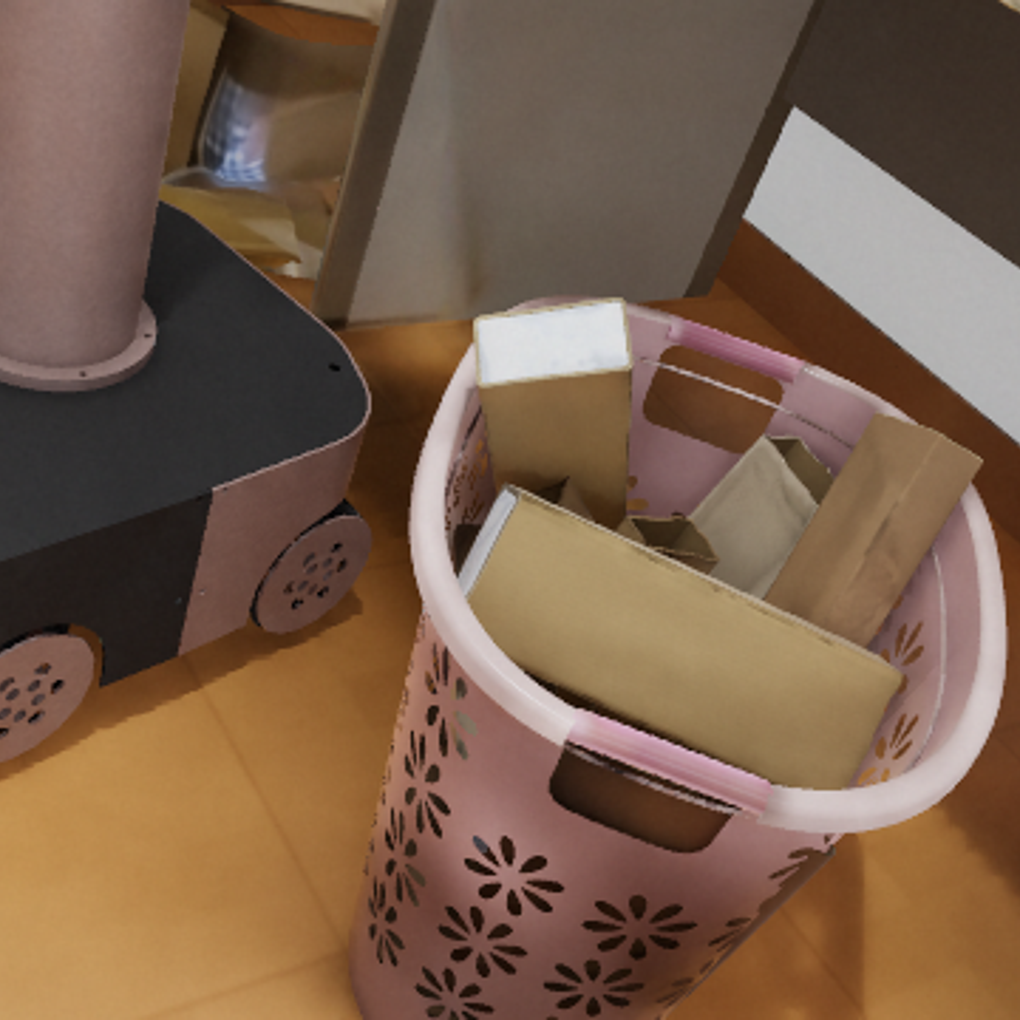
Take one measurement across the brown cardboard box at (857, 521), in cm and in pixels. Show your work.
Physical span: about 8.3 cm
Endpoints: (821, 499), (923, 560)
Span in pixels = sqrt((923 - 821)^2 + (560 - 499)^2) = 119 px
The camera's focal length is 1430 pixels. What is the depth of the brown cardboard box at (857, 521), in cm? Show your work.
Distance = focal length * physical span / span in pixels = 1430 * 8.3 / 119 = 99.7 cm
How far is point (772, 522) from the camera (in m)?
1.082
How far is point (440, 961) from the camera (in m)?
0.976
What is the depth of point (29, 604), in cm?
107.7
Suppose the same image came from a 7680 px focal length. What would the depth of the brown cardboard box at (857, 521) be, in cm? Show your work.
Distance = focal length * physical span / span in pixels = 7680 * 8.3 / 119 = 535.7 cm
